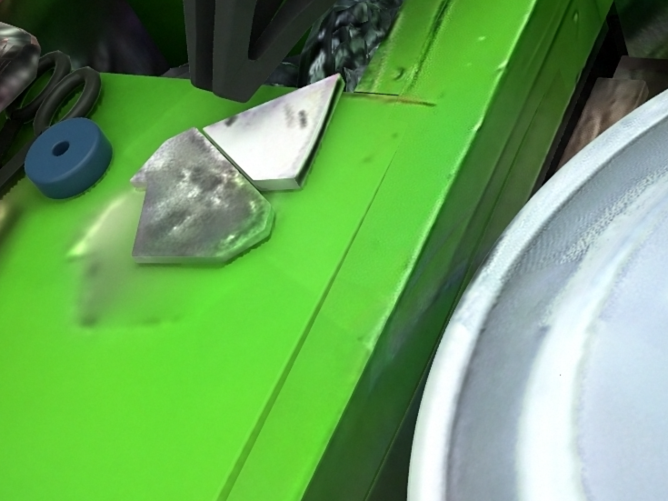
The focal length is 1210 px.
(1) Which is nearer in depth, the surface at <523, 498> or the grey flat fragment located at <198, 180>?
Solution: The surface at <523, 498>
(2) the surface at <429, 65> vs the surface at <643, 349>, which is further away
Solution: The surface at <429, 65>
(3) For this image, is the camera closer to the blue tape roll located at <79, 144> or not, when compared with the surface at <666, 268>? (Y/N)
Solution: N
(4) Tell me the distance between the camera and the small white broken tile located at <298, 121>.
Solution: 41.1 centimetres
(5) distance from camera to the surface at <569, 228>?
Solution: 32.7 centimetres
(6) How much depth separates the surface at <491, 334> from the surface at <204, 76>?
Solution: 8.5 centimetres
